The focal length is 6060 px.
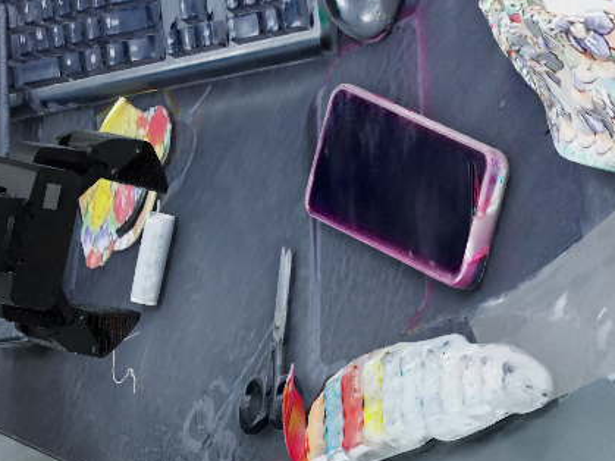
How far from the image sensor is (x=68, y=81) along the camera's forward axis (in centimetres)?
383.7

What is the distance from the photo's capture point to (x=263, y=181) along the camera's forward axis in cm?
367.5

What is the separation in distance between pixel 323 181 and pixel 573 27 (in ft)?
1.085

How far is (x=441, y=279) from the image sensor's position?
3487 mm

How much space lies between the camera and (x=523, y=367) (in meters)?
3.411

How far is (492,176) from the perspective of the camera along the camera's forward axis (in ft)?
11.375

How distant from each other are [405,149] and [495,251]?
10.1 centimetres

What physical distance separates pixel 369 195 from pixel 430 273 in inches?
3.46

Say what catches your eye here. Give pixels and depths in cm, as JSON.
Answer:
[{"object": "white thread spool", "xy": [151, 250], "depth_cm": 373.3}, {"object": "phone", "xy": [420, 171], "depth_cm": 352.4}, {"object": "black handled scissors", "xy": [270, 388], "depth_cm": 362.9}]

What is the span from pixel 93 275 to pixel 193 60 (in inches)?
6.58

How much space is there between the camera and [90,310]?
3453 millimetres

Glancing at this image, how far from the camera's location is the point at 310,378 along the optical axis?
360.3 centimetres

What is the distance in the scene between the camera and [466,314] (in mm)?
3489

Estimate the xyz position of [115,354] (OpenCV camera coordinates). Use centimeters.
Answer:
(-12.0, 7.7, 377.5)

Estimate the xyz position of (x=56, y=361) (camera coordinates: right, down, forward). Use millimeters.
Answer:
(-158, 83, 3827)
